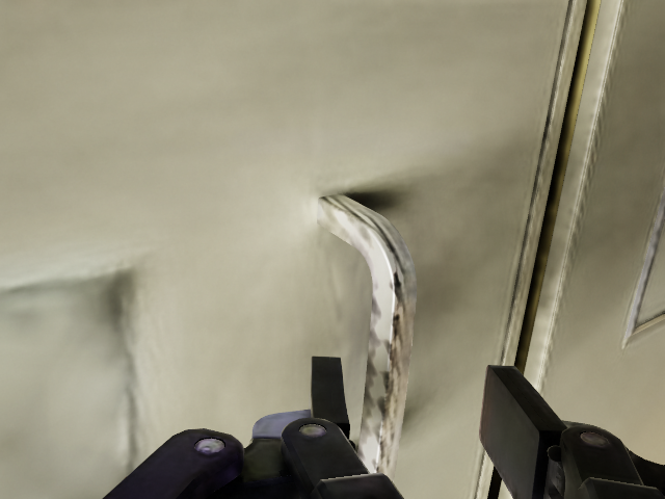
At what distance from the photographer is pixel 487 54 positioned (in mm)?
192

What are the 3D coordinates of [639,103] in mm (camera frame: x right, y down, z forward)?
(110, -52, 237)

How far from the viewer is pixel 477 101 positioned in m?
0.196

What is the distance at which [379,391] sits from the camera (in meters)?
0.164

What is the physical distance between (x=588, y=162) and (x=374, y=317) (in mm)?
114

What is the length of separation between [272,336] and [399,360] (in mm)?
35

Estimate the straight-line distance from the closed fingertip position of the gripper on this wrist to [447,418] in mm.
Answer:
81

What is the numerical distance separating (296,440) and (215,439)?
0.014 meters

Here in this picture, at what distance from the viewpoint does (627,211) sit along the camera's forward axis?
0.851 ft

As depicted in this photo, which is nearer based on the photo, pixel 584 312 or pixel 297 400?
pixel 297 400

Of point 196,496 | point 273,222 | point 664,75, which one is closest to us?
point 196,496

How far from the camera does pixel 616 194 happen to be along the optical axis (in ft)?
0.818

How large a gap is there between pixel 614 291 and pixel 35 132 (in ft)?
0.773

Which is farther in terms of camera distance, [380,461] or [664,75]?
[664,75]

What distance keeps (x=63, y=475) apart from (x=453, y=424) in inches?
5.80

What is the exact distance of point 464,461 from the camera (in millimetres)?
265

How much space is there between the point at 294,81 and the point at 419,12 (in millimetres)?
42

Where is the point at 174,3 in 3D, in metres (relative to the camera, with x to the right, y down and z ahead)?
(-0.031, -0.048, 0.129)

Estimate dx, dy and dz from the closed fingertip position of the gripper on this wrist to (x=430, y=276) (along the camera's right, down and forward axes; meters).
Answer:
(0.011, -0.030, 0.039)

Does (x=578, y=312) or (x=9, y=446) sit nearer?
(x=9, y=446)

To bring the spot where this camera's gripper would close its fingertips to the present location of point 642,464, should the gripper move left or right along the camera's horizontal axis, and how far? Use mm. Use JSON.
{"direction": "right", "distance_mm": 40}

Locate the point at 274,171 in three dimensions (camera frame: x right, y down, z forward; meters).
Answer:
(-0.014, -0.019, 0.158)

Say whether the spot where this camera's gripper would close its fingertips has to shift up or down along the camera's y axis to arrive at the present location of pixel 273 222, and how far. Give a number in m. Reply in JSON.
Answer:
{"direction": "up", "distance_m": 0.045}

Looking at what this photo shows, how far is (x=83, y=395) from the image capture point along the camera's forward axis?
0.477 feet

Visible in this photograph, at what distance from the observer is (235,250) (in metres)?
0.158

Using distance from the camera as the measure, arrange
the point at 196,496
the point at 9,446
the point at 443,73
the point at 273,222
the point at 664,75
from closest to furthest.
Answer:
1. the point at 196,496
2. the point at 9,446
3. the point at 273,222
4. the point at 443,73
5. the point at 664,75

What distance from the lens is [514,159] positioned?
0.715 feet
